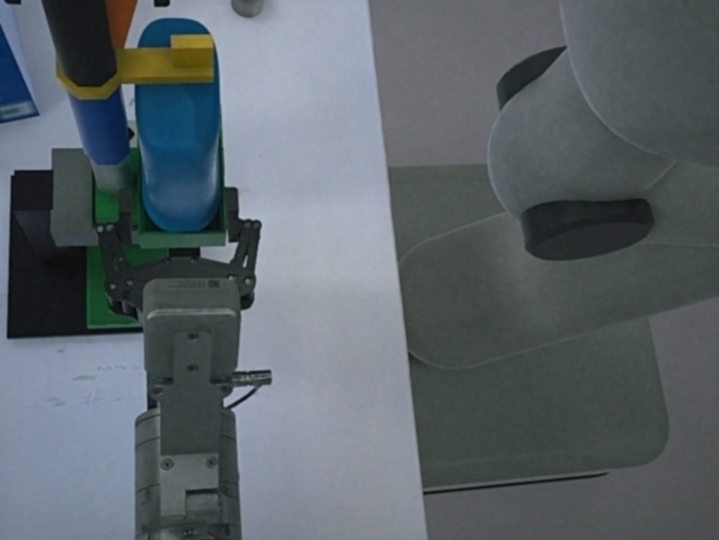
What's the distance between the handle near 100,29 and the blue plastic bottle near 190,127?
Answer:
Straight line: 0.078 m.
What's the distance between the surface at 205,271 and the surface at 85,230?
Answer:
Straight line: 0.148 m.
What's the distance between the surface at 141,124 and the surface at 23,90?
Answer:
Straight line: 0.347 m.
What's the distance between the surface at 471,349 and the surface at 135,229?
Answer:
Straight line: 0.561 m.
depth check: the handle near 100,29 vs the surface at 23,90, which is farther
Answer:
Probably the surface at 23,90.
